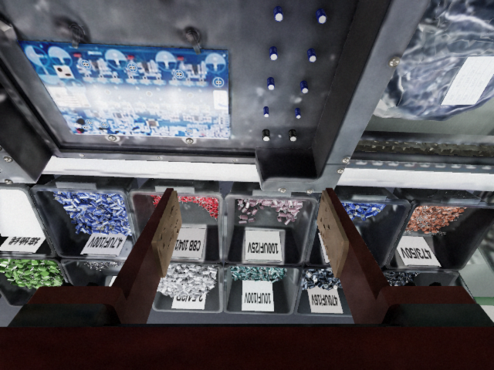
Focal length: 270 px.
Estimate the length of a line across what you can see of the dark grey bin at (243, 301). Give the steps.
Physical size: about 11.7 cm
Edge pixels: (224, 287), (297, 290)
Size in pixels = sqrt((297 - 224)^2 + (290 - 287)^2) = 73 px
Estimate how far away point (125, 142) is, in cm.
29.9
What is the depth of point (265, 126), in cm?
27.9
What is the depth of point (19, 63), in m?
0.227
